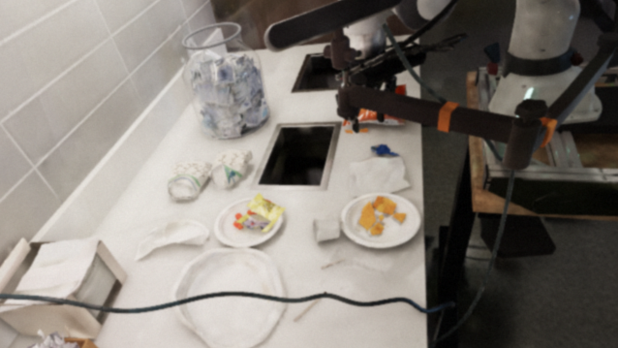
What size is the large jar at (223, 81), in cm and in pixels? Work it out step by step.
Actual size ≈ 31.2 cm
Edge pixels: (210, 25), (238, 138)
Size in the image = sqrt((238 - 210)^2 + (138 - 25)^2) = 116 px
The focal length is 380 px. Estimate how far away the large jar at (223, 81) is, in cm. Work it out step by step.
Depth = focal length * actual size / size in the image = 380 * 31.2 / 116 = 102.2 cm
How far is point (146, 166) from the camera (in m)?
1.078
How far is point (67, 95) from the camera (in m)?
0.846
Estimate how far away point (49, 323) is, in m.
0.674
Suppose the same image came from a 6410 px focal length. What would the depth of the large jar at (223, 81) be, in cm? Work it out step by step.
Depth = focal length * actual size / size in the image = 6410 * 31.2 / 116 = 1724.1 cm
